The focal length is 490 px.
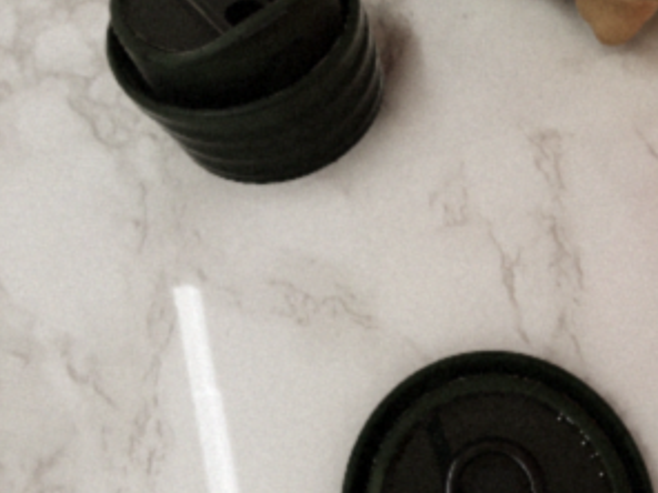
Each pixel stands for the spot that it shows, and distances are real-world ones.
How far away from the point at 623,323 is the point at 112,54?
0.646 feet

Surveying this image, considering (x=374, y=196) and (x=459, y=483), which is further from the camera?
(x=374, y=196)

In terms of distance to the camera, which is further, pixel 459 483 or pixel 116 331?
pixel 116 331

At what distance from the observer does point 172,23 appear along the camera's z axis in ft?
0.580

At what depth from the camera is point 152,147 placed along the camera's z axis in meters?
0.228

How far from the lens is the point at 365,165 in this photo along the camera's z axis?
0.196 meters

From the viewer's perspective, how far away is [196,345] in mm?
184

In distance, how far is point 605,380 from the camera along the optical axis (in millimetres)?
138

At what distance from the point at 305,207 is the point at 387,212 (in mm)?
32

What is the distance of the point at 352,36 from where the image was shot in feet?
0.569

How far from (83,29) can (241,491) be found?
22.3 cm

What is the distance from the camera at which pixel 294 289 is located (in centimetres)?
18.3

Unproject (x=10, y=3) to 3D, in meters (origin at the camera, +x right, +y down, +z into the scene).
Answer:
(-0.142, -0.116, 0.289)

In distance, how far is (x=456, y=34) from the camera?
0.695 ft

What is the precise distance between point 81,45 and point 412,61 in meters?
0.154

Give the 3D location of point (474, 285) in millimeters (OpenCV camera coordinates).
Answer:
(54, 14, 164)
